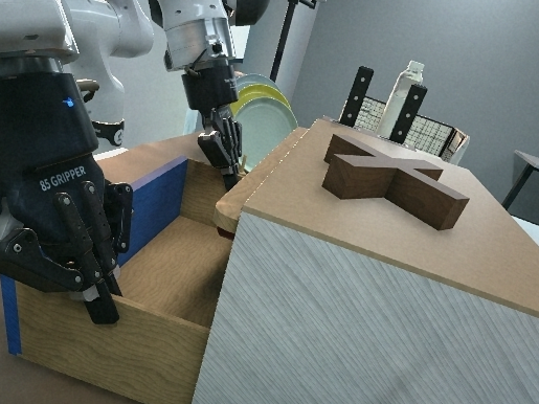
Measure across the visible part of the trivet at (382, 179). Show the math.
Physical size: about 13.0 cm
Endpoints: (323, 160), (465, 206)
Apparent size = sqrt((465 - 323)^2 + (206 - 160)^2) = 149 px
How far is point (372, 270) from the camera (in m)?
0.218
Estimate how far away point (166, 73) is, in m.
1.957
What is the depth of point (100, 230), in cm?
27.3
